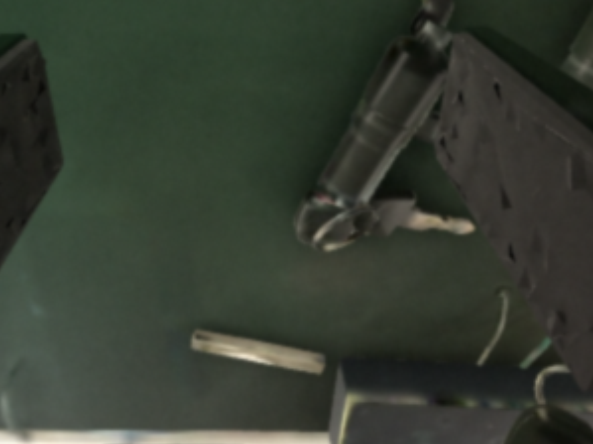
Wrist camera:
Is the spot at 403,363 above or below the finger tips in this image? below
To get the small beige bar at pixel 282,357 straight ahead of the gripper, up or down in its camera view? down
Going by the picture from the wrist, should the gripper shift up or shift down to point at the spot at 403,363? down
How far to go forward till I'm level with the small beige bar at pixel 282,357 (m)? about 0.080 meters
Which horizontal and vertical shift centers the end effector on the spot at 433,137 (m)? right by 0.060 meters; down by 0.045 meters
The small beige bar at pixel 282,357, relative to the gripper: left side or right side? right
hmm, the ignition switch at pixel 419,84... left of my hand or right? right
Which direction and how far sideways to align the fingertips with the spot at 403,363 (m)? right by 0.064 meters
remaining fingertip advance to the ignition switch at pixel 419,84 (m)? about 0.066 meters
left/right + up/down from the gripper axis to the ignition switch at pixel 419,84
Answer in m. right by 0.049 meters; down by 0.022 meters
